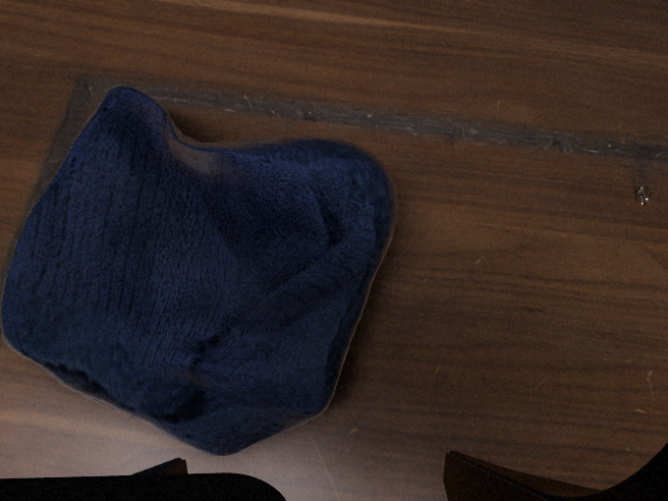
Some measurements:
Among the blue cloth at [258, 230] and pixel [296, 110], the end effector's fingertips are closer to the blue cloth.
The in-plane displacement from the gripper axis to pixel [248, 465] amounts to 0.04 meters left and 0.15 meters down.
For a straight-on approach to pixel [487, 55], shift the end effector 0.15 meters right and 0.07 meters up.
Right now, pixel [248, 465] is 0.20 meters from the gripper tips.
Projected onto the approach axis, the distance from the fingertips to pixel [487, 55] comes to 0.34 meters.
